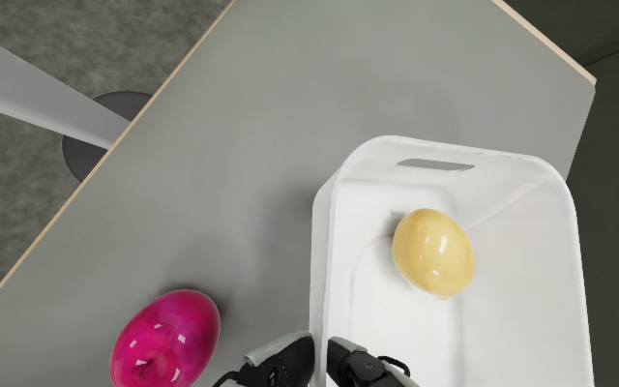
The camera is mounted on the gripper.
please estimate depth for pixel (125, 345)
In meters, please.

around 0.138 m

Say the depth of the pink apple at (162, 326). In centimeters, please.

around 14.3 cm

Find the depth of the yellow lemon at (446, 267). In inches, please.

around 5.8 in

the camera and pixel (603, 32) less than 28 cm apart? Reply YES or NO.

NO

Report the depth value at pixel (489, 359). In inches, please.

around 7.2 in

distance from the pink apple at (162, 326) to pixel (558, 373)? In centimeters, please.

around 31.8 cm

